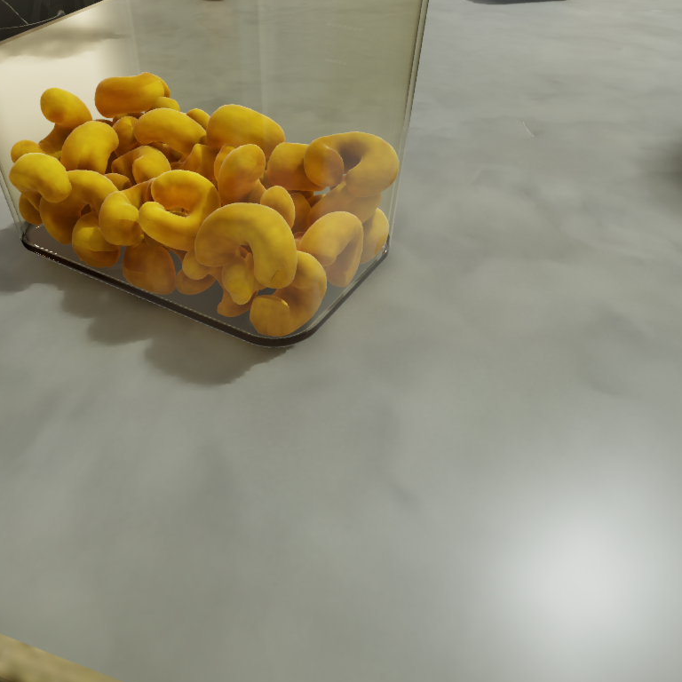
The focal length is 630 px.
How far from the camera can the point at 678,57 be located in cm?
49.5

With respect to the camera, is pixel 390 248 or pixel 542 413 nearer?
pixel 542 413

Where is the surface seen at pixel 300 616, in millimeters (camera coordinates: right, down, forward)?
(-10, 65, 146)

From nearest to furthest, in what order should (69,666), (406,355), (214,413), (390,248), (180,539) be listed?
(69,666)
(180,539)
(214,413)
(406,355)
(390,248)

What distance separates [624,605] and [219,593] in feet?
0.317

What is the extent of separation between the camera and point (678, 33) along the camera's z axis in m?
0.548

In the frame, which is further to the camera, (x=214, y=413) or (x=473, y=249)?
(x=473, y=249)

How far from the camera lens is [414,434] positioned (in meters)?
0.191

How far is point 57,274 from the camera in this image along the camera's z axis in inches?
9.73

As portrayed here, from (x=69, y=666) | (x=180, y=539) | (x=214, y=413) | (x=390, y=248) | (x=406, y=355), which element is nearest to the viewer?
(x=69, y=666)

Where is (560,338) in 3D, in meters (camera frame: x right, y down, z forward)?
(0.078, -0.001, 0.229)

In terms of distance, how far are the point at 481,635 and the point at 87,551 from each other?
3.86 inches

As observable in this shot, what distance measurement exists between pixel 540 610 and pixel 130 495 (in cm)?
10.8

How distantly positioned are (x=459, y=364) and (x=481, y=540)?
6.8cm

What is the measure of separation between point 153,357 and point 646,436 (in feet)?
0.522

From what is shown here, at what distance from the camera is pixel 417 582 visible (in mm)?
154

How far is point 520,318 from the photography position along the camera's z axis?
0.238 meters

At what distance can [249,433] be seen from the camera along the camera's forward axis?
0.617ft

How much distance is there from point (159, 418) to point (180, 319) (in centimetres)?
5.0

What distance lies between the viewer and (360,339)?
0.224 metres

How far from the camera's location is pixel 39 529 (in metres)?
0.159

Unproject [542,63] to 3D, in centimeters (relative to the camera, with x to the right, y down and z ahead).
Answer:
(14.7, -20.4, 47.6)

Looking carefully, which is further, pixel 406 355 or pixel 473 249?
pixel 473 249
